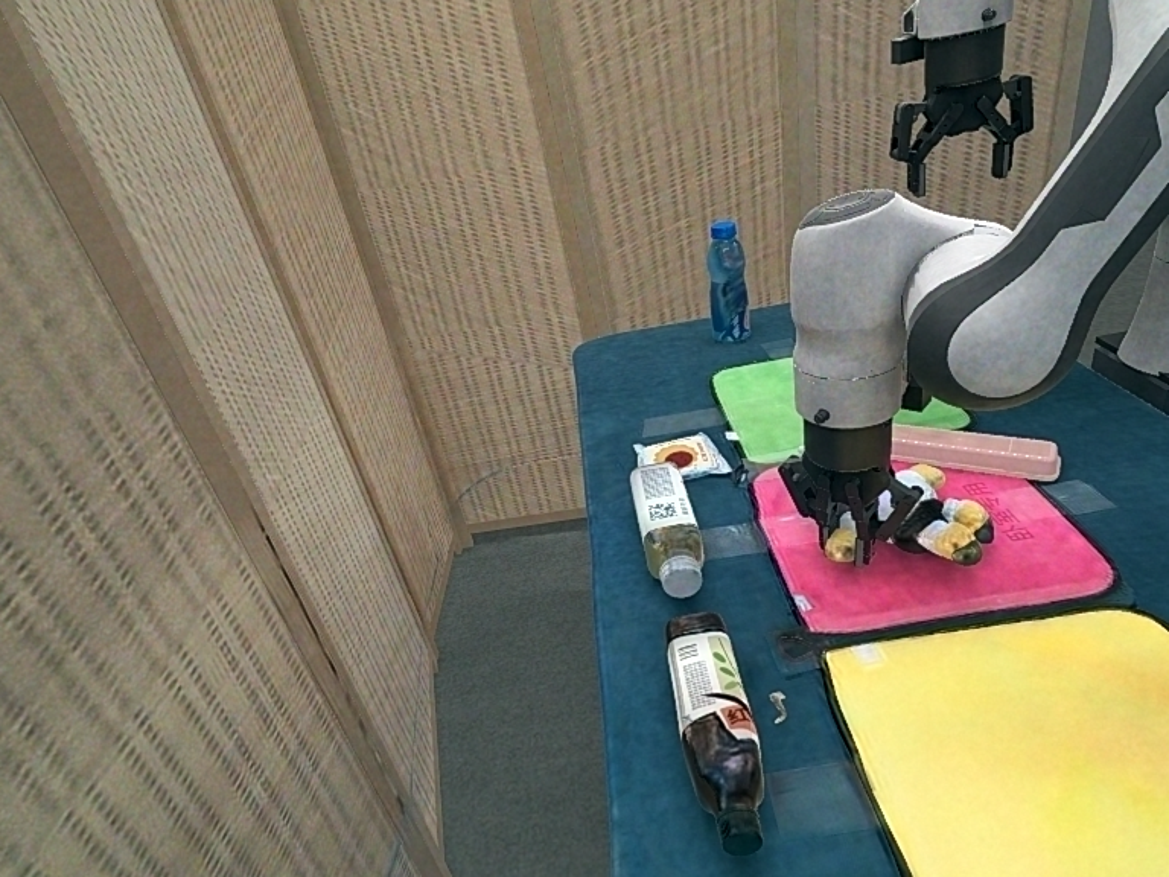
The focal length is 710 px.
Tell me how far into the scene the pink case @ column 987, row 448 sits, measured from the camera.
31.7 inches
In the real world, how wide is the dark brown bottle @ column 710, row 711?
2.2 inches
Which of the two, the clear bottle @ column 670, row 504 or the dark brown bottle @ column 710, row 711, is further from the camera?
the clear bottle
